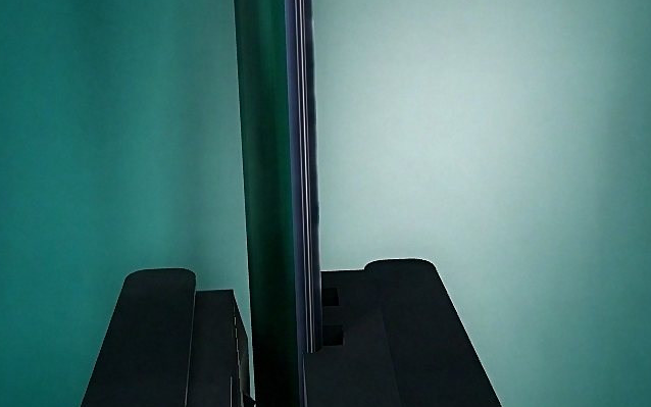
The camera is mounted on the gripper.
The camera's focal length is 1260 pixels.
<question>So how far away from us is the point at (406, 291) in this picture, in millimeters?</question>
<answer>64</answer>
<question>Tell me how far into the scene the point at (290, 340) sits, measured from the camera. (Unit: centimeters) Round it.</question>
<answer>6</answer>
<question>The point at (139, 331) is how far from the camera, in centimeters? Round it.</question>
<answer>6</answer>
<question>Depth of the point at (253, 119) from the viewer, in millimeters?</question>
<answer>61</answer>
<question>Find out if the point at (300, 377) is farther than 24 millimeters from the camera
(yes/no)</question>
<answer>yes</answer>
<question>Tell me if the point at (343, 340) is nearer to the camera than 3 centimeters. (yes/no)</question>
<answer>no</answer>
